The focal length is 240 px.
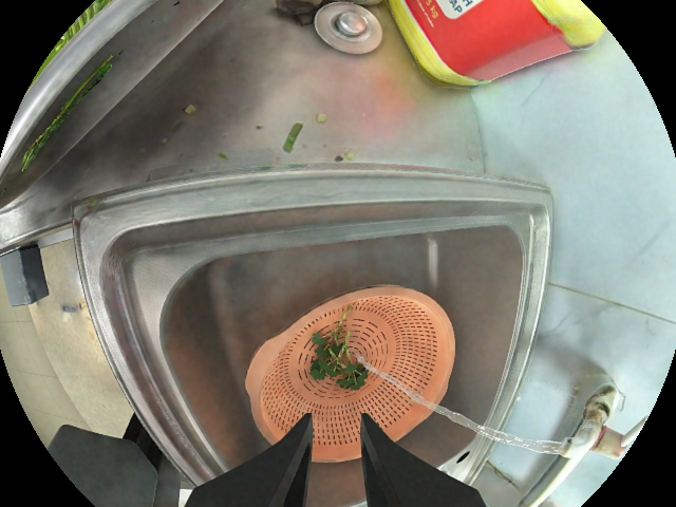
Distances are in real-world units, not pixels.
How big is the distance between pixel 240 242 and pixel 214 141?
0.449 ft

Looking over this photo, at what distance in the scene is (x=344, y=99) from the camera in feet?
0.746

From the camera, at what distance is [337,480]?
0.260m

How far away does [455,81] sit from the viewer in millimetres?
231

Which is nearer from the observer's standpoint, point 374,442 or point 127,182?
point 374,442

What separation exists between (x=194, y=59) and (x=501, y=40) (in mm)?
314

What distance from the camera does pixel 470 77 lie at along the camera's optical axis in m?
0.219

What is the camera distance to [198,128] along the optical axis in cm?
18.7

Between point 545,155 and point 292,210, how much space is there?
31.5 centimetres

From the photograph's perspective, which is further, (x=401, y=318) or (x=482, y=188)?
(x=401, y=318)

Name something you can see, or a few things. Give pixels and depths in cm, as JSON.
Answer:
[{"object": "coriander sprig", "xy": [324, 365], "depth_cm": 31.6}, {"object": "steel sink stopper", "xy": [354, 20], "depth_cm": 18.7}]

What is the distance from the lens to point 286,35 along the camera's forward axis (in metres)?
0.192

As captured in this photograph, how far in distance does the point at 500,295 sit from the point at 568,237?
12.1cm

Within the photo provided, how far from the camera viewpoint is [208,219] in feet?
0.350

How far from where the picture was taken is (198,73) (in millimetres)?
173

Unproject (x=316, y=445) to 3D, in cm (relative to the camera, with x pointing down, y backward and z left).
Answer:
(29.3, -28.8, 3.3)

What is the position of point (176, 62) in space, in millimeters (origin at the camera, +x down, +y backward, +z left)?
(-205, -161, 173)

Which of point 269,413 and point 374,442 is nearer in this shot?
point 374,442
